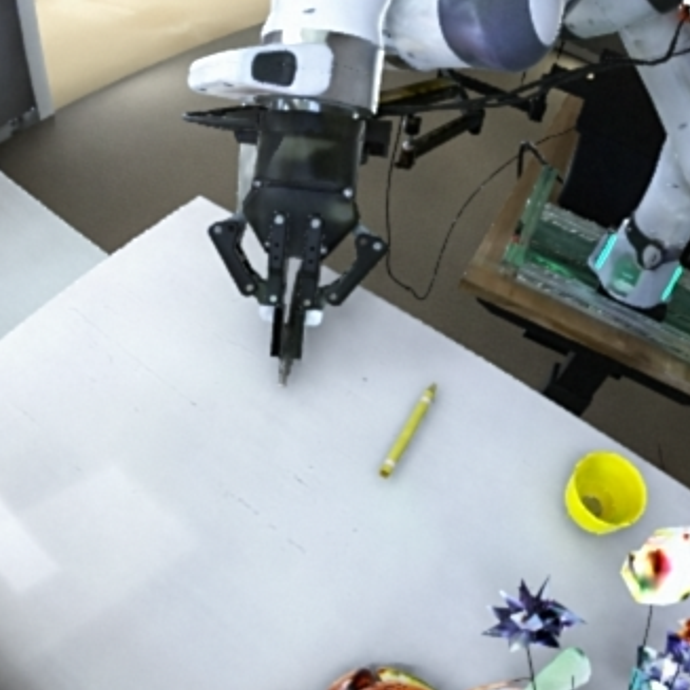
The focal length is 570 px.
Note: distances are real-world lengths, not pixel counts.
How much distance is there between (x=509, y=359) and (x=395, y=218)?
0.784 meters

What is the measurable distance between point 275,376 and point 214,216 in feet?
0.678

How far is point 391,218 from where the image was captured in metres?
2.274

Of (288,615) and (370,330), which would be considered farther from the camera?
(370,330)

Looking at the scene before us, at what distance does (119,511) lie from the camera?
36.1 centimetres

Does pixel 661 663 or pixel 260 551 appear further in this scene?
pixel 260 551

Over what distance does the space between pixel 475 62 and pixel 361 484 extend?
310 mm

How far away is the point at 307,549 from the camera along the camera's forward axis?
0.357m

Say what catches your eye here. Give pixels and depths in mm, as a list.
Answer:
- yellow bowl [617,484]: 385 mm

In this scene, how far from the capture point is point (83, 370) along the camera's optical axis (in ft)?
1.408

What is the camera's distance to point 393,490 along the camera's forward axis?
0.389 metres

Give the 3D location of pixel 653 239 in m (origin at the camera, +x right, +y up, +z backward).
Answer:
(0.529, 0.185, -0.871)

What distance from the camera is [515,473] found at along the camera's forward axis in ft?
1.322

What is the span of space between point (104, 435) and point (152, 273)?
169 millimetres

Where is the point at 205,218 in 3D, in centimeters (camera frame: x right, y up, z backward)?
(-14.1, 12.6, -55.3)

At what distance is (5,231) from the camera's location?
0.829 meters

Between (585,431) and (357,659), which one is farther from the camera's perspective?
(585,431)

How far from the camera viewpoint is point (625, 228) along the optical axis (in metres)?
0.938
